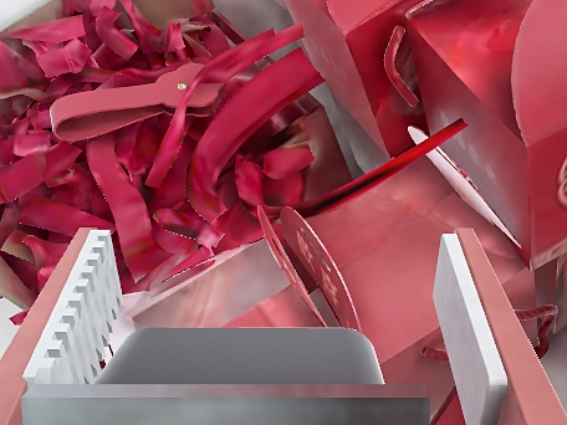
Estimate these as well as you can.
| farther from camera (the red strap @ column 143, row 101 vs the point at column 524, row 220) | red strap @ column 143, row 101 |
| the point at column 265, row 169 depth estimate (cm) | 35.6 |
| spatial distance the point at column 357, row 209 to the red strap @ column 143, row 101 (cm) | 12.6 |
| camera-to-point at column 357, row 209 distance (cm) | 33.5 |
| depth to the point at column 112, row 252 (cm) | 13.9 |
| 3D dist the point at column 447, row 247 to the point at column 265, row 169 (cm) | 23.1 |
